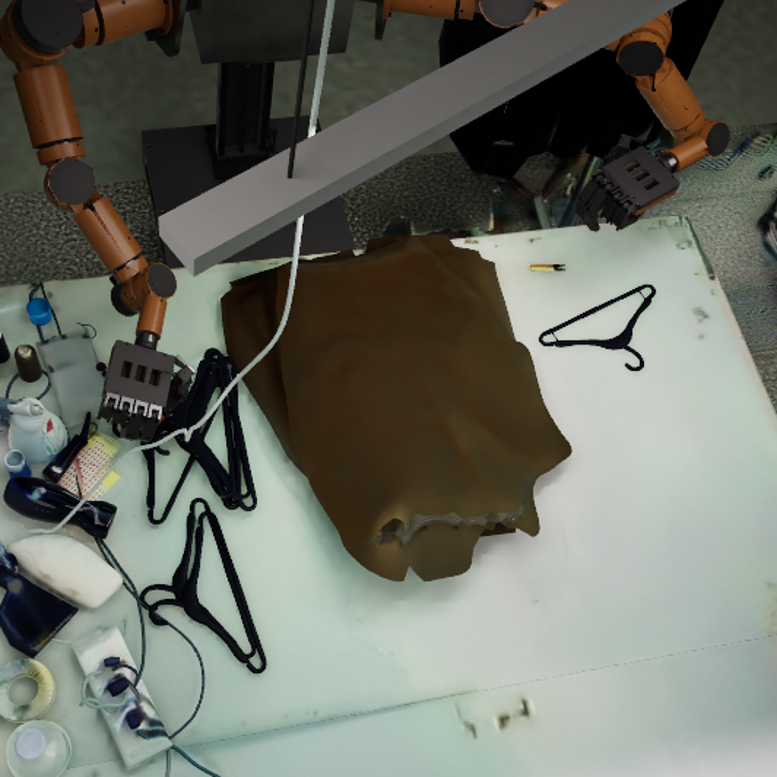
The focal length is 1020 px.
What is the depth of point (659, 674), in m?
2.149
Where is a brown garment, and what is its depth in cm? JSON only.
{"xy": [433, 371], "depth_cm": 227.0}
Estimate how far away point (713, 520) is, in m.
2.319
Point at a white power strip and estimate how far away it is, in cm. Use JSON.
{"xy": [143, 712], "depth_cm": 195.2}
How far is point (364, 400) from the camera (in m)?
2.205
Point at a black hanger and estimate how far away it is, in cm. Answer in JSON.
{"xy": [189, 596], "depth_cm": 207.9}
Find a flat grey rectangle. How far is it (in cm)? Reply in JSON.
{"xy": [76, 379], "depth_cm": 225.3}
